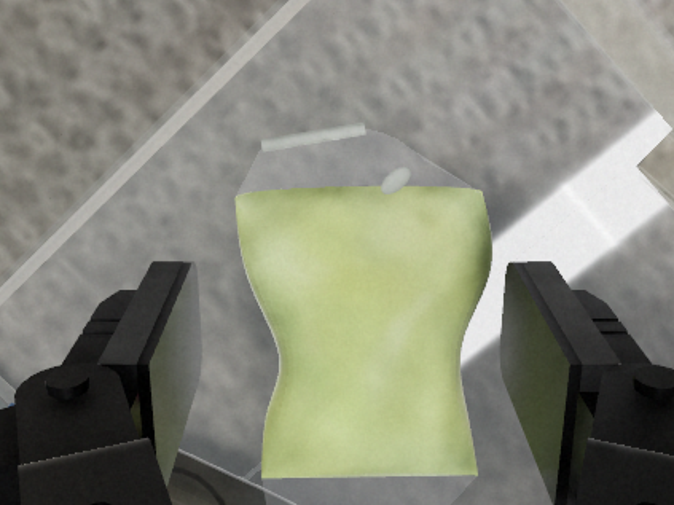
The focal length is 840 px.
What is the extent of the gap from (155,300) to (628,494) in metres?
0.073

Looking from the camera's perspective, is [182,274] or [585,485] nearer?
[585,485]

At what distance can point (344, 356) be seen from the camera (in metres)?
0.139

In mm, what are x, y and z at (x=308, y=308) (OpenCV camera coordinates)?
(-5, 9, 139)

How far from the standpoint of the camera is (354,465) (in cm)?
14.8

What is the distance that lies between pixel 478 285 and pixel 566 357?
33 millimetres

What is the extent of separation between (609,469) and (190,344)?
76mm

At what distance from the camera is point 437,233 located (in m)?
0.138

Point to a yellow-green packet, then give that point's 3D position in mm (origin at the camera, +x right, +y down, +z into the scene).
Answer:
(386,289), at (8, 6, 136)

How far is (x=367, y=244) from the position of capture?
0.137m

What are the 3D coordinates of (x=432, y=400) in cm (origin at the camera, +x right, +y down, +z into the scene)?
(1.6, 2.5, 14.3)

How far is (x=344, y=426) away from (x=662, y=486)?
0.074 m

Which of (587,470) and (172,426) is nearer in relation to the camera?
(587,470)

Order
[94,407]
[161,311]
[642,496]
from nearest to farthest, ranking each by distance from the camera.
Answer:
[642,496] < [94,407] < [161,311]

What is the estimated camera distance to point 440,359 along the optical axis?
141 millimetres

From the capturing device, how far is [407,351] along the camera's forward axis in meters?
0.139

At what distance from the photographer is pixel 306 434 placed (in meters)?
0.146

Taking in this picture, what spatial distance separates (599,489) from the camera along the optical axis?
0.245 ft
